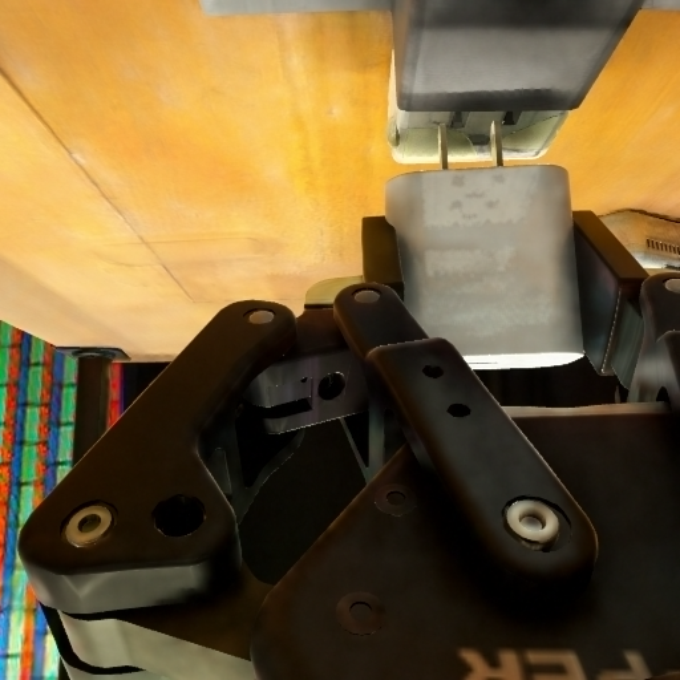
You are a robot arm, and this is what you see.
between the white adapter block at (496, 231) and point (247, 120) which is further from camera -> Point (247, 120)
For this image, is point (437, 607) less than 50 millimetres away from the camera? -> No
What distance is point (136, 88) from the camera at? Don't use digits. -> One hundred ninety-eight millimetres
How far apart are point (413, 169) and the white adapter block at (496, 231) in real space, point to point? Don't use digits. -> One hundred nineteen millimetres
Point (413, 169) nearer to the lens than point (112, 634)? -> No
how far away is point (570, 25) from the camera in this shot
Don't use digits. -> One hundred thirty millimetres
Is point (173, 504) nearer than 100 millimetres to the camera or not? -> Yes
